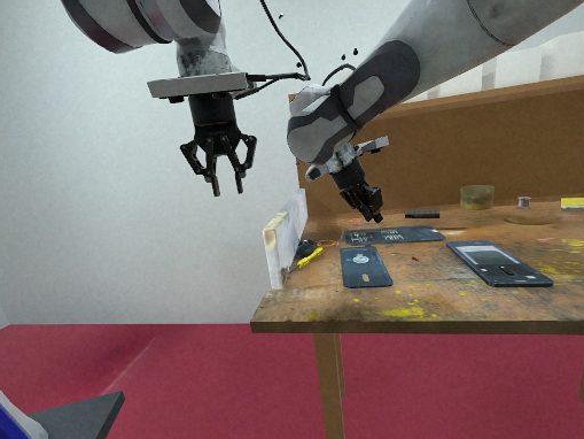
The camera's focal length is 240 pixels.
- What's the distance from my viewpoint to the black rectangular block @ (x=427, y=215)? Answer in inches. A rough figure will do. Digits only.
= 27
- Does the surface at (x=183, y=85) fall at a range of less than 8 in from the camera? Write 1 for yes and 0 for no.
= 0
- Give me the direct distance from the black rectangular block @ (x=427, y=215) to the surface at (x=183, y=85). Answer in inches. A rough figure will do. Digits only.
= 26
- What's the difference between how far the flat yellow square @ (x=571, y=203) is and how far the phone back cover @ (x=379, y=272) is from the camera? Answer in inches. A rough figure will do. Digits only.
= 8
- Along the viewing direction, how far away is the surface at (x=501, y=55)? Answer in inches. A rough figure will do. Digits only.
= 23
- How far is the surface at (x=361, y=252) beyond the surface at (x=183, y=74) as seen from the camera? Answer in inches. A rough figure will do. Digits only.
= 5
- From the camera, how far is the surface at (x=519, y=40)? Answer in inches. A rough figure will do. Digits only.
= 9
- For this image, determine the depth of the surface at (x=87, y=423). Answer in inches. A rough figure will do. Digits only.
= 8
